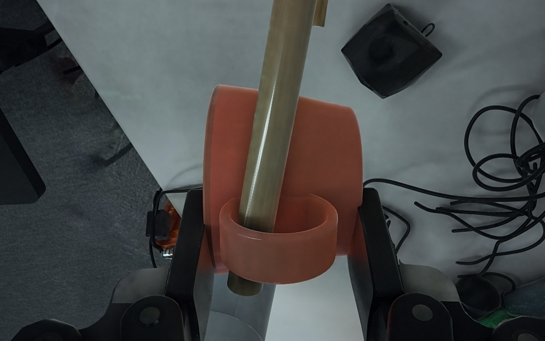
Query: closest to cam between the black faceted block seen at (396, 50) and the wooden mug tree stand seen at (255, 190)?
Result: The wooden mug tree stand.
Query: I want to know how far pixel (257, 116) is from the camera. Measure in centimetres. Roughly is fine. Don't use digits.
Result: Ten centimetres.
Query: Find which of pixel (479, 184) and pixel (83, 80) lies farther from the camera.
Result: Pixel (83, 80).
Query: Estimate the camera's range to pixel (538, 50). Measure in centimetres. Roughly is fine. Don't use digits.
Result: Thirty-nine centimetres.
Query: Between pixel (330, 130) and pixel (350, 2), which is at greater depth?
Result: Pixel (350, 2).
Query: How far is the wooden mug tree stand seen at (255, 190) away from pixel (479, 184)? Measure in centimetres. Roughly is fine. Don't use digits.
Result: Thirty-three centimetres.
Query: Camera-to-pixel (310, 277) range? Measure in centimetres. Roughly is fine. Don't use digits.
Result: Ten centimetres.
